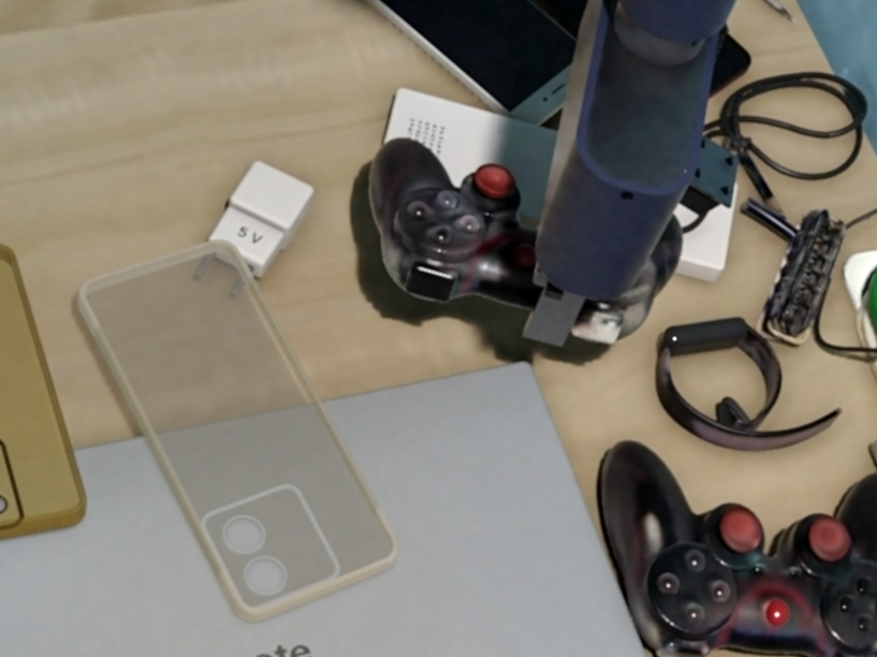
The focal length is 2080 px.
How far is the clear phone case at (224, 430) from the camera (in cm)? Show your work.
True size ≈ 8.4 cm
Edges: (158, 464), (313, 385)
Size in pixels = √((313 − 158)² + (464 − 385)²) = 174 px
Depth = focal length × true size / size in pixels = 2080 × 8.4 / 174 = 100.4 cm
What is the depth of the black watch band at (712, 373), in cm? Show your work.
True size ≈ 8.6 cm
Edges: (665, 329), (790, 445)
Size in pixels = √((790 − 665)² + (445 − 329)²) = 171 px
Depth = focal length × true size / size in pixels = 2080 × 8.6 / 171 = 104.6 cm
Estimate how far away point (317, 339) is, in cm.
102.2
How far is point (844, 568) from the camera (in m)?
0.981
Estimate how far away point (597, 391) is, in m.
1.045
